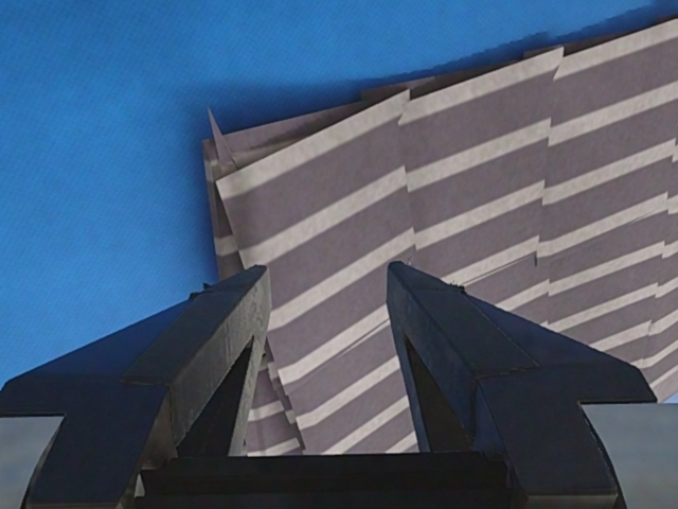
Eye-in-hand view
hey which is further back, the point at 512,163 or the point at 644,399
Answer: point at 512,163
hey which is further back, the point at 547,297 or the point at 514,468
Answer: point at 547,297
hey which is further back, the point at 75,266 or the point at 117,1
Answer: point at 75,266
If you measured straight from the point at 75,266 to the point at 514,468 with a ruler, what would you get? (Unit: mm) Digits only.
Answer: 160
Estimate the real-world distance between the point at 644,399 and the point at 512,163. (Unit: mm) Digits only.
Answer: 164
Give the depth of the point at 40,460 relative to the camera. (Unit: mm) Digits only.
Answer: 76
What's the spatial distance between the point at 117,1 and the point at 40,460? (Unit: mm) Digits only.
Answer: 127
